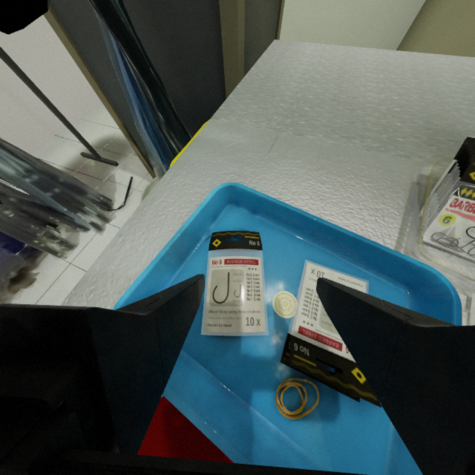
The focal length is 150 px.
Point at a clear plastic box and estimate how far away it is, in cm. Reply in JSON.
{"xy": [444, 160], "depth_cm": 22.5}
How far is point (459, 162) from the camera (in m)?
0.193
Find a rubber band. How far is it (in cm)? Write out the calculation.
Pixel: (300, 409)
Edges: (275, 398), (318, 398)
Size in the image = 318 - 275 = 43 px
Physical size ≈ 3.8 cm
Depth = focal length × physical size / size in the image = 150 × 3.8 / 43 = 13.3 cm
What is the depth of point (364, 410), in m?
0.129
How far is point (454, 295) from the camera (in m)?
0.141
